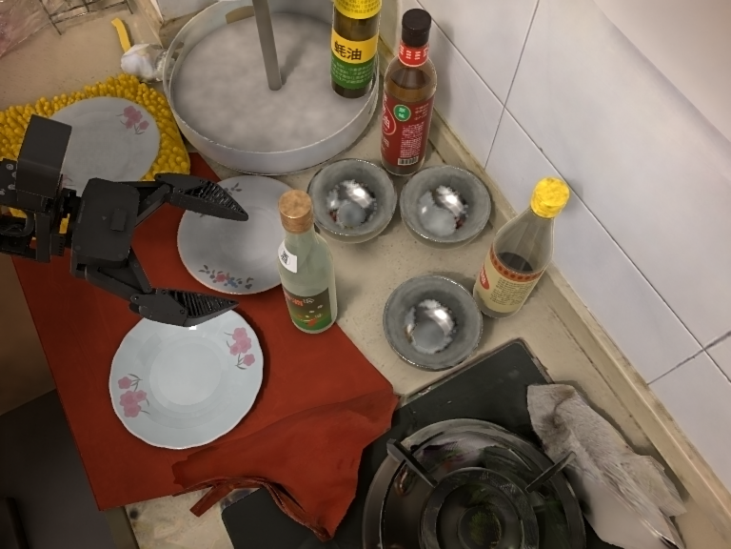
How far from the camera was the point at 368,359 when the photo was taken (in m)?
0.716

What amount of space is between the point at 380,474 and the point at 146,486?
25.2cm

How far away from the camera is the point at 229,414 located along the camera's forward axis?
26.44 inches

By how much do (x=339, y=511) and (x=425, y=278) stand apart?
0.887 ft

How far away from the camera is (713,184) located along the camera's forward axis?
0.460 meters

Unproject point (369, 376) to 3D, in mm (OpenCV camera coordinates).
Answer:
(5, 118, 705)

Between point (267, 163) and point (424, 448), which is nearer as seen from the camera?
point (424, 448)

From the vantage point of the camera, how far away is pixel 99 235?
0.534 m

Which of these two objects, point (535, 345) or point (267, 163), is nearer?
point (535, 345)

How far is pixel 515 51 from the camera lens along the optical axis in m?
0.609

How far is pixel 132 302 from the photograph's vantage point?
1.829 feet

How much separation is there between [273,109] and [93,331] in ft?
1.244

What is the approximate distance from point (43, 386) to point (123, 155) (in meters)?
0.750

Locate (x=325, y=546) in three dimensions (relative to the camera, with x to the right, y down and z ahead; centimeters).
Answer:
(-4.1, 28.0, 62.5)

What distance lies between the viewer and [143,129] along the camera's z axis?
0.828 m

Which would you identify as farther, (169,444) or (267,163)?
(267,163)

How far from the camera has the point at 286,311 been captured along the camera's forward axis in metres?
0.738
